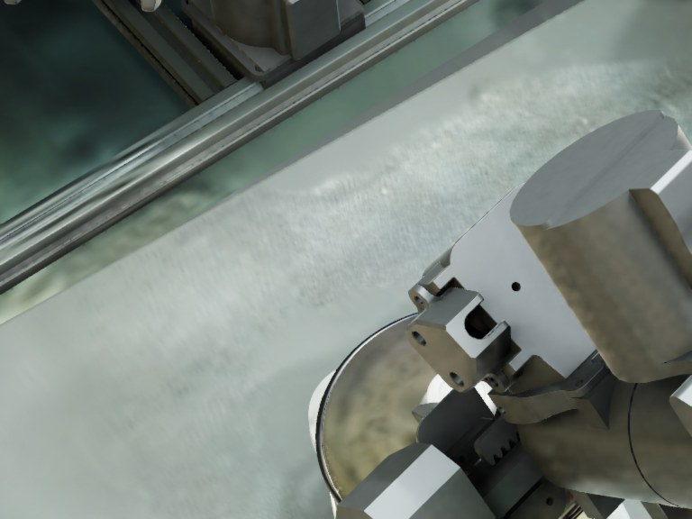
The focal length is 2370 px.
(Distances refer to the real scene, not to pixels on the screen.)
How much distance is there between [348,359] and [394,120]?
20.4 cm

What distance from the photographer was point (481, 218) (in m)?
0.772

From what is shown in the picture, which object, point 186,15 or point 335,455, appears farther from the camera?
point 186,15

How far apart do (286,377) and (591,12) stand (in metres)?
0.246

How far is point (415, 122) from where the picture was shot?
1103 millimetres

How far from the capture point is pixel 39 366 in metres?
1.041

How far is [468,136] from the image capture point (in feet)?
3.597

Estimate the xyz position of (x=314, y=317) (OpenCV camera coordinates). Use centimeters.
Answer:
(-1.4, 2.6, 104.4)

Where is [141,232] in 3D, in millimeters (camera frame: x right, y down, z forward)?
(-93, -12, 1080)

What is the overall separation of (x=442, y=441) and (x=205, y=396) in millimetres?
230

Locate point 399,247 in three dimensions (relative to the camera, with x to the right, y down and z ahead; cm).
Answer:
(2.4, -0.5, 106.3)

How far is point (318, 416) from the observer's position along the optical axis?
0.917 m

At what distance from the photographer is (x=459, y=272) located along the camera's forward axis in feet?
2.510

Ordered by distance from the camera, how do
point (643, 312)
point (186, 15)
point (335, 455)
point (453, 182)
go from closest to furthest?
point (643, 312) < point (335, 455) < point (453, 182) < point (186, 15)

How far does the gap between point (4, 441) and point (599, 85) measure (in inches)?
12.71

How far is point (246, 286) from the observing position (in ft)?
3.467

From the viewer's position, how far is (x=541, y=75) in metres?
1.114

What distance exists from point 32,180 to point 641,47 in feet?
0.962

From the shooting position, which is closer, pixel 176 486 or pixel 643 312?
pixel 643 312

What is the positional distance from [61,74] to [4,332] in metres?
0.150

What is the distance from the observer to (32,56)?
3.766 feet

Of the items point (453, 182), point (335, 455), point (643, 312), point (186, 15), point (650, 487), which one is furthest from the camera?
point (186, 15)
